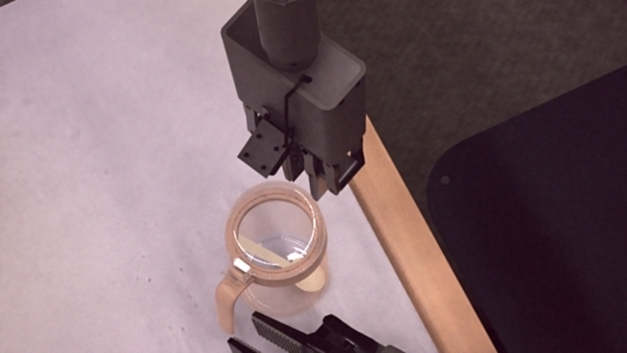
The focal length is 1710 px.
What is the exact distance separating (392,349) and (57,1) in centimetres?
49.8

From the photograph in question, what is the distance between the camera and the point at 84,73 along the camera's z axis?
1.528m

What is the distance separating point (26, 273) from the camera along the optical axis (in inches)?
56.97

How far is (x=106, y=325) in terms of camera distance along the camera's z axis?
1.424 m

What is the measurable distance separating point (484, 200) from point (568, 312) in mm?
160

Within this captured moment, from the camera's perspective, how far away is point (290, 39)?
108.2 centimetres

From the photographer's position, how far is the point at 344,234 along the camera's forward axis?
145.1cm

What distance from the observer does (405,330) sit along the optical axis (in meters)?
1.412

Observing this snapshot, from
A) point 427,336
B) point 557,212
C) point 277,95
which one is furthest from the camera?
point 557,212

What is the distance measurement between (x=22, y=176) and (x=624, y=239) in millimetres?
723

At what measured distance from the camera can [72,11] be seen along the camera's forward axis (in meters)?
1.555

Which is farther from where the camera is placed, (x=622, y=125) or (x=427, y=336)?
(x=622, y=125)

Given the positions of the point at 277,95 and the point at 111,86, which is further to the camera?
the point at 111,86

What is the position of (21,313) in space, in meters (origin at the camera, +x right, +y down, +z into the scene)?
(-0.245, 0.115, 1.432)

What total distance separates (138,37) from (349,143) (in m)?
0.405

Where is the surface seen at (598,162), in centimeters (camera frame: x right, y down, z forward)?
(32.2, -1.6, 193.0)

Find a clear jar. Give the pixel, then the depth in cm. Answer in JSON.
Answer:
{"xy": [258, 227], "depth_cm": 133.2}

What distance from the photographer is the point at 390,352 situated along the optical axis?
4.190 ft
